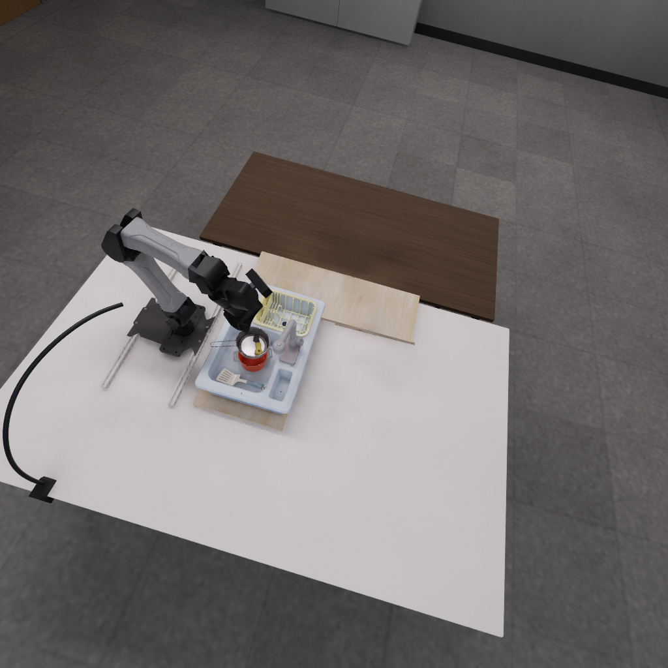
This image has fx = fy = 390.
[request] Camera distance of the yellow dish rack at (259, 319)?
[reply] roughly 130cm
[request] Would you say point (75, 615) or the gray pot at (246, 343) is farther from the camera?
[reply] point (75, 615)
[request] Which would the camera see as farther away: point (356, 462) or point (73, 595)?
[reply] point (73, 595)
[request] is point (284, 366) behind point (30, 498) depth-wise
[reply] no
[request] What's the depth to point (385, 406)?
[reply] roughly 126cm
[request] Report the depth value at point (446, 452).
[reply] roughly 121cm
